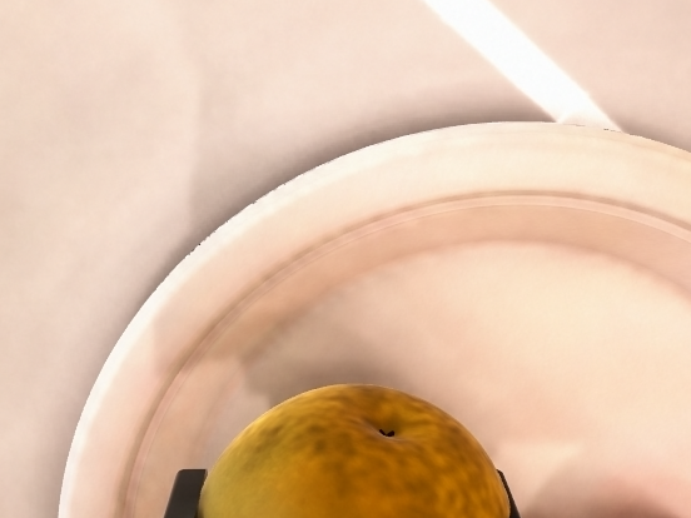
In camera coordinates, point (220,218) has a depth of 217 mm.
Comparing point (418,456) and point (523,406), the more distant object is point (523,406).
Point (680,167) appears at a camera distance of 193 mm.
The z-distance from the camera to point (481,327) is 220 mm.
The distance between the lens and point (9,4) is 203 mm.
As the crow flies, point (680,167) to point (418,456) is 88 mm.
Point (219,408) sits 225 mm from the camera.
